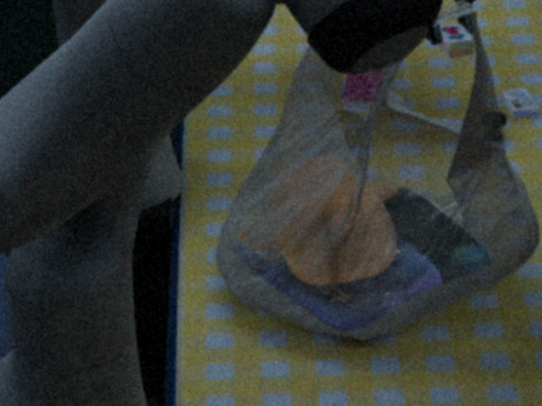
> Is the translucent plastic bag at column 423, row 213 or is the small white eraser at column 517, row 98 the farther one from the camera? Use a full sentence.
Between the translucent plastic bag at column 423, row 213 and the small white eraser at column 517, row 98, the object deeper in the scene is the small white eraser.
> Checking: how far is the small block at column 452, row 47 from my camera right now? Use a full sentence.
The scene depth at the small block at column 452, row 47 is 2.43 m.
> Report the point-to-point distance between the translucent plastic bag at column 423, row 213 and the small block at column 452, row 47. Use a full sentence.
The segment joining the translucent plastic bag at column 423, row 213 and the small block at column 452, row 47 has a length of 0.35 m.
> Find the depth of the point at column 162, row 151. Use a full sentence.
The point at column 162, row 151 is at a depth of 2.38 m.
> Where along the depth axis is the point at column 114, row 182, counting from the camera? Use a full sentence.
In camera coordinates, the point at column 114, row 182 has a depth of 1.83 m.
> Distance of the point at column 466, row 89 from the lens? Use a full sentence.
From the viewpoint of this photo, the point at column 466, row 89 is 2.63 m away.
